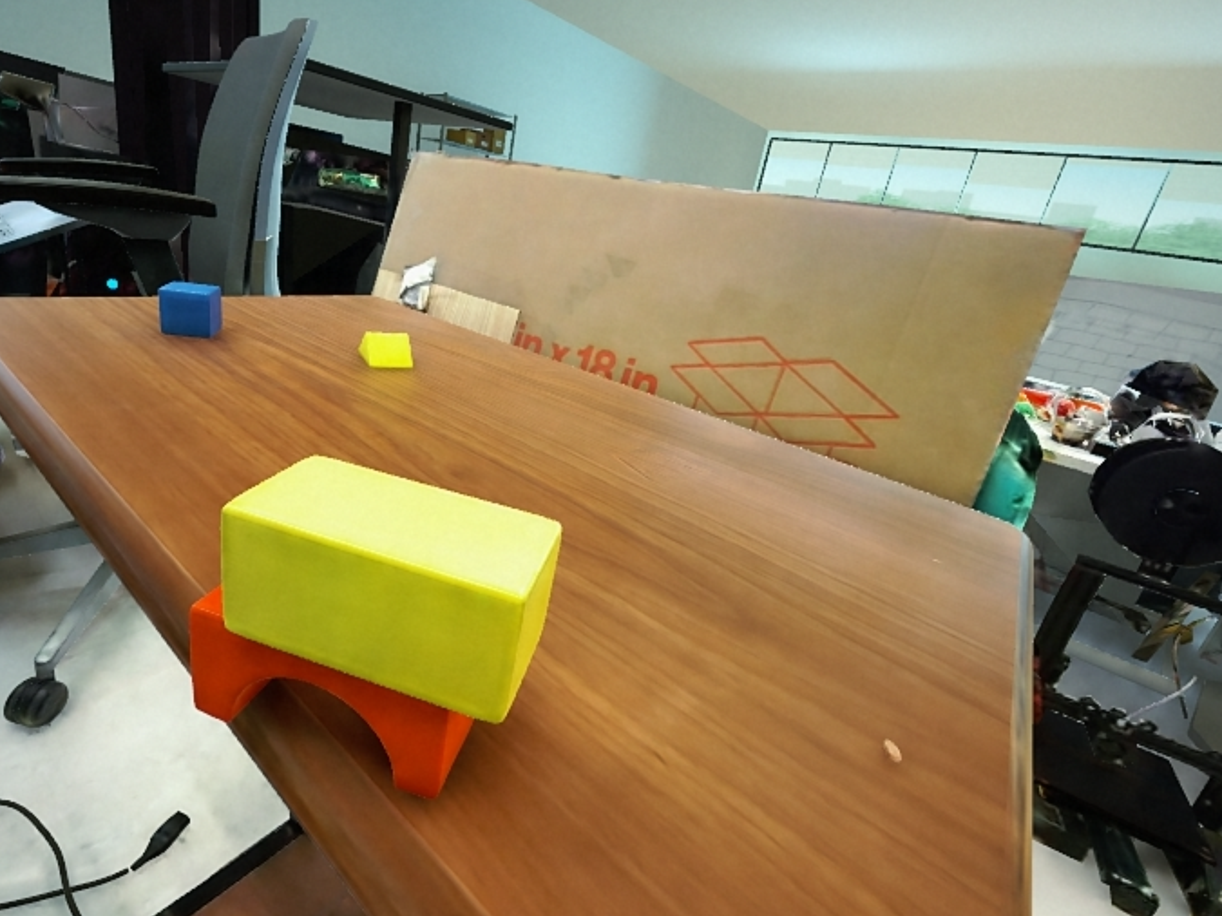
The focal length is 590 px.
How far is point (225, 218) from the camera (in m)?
1.18
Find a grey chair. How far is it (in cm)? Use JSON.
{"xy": [257, 125], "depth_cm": 88.5}
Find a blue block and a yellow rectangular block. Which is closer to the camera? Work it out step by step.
Blue block: pixel (187, 315), depth: about 39.1 cm
Yellow rectangular block: pixel (437, 610), depth: about 10.2 cm
Depths: 10.2 < 39.1
Closer: yellow rectangular block
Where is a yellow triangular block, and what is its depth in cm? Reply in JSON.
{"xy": [381, 344], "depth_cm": 40.6}
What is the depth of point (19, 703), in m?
0.88
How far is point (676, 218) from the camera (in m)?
0.47
